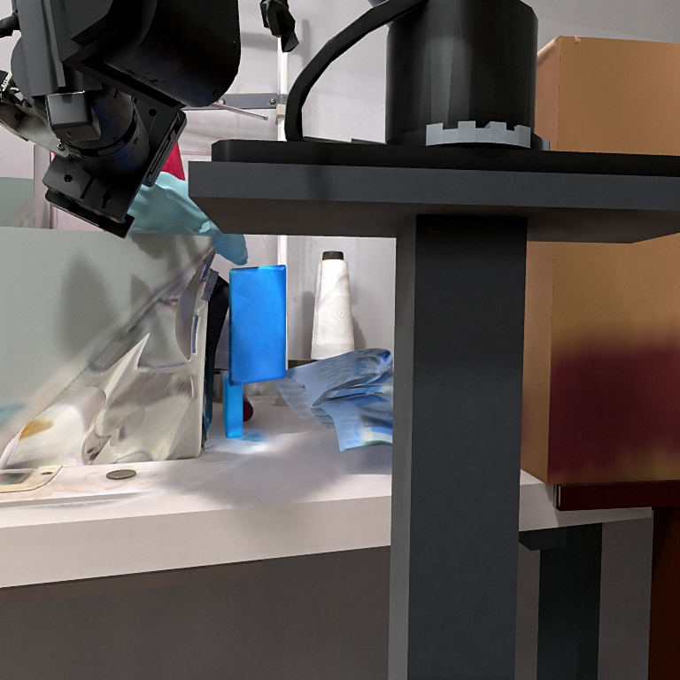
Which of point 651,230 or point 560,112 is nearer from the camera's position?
point 651,230

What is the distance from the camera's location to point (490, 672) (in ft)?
0.722

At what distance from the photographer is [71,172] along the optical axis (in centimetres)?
40.9

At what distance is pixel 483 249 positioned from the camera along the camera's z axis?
212 mm

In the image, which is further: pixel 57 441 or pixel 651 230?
pixel 57 441

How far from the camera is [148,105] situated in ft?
1.385

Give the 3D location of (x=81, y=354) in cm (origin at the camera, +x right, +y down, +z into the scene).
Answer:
(-25.1, 1.4, 52.5)

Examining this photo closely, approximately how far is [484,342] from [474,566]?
3.55 inches

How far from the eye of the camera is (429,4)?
0.204m

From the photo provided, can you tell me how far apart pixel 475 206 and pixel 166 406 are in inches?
16.85

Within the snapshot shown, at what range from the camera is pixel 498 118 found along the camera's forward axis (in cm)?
20.2

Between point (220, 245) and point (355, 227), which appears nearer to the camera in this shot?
point (355, 227)

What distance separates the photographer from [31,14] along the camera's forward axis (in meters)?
0.309

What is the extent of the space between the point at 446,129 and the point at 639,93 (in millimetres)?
326

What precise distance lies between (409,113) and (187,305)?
0.377 metres

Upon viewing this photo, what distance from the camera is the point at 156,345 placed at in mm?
542

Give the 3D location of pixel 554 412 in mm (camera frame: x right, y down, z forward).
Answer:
(177, 59, 447)

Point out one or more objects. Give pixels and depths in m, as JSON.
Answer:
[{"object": "white thread cone", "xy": [329, 343], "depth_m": 0.869}]
